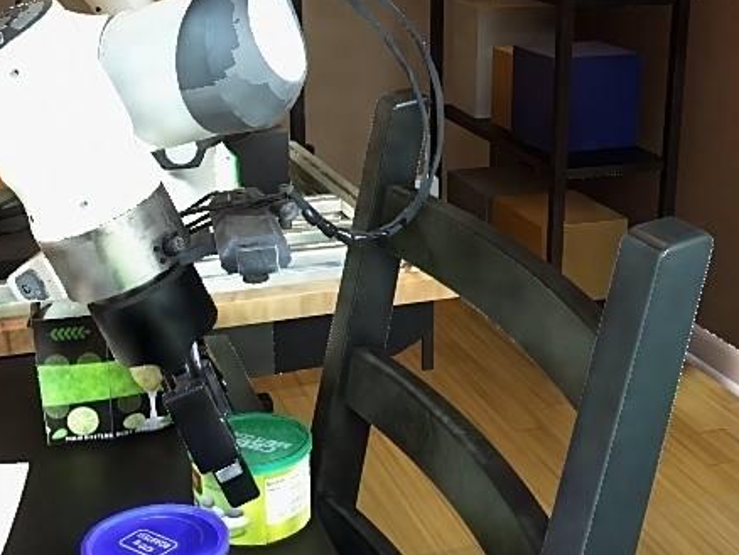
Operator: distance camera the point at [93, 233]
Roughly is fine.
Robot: 0.77 m
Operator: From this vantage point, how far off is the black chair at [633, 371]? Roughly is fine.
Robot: 0.58 m
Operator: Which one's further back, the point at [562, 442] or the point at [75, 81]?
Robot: The point at [562, 442]
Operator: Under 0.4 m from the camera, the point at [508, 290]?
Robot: No
